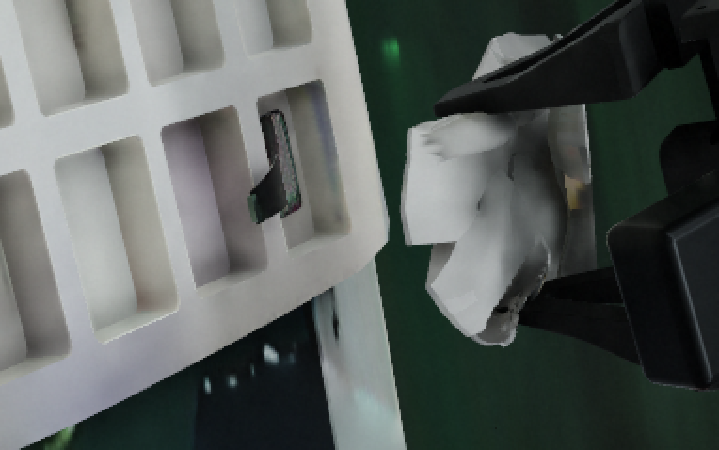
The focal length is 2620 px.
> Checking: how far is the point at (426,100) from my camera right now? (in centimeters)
97.7
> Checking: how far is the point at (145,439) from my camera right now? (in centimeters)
77.3
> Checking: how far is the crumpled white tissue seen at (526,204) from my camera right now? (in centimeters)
75.5
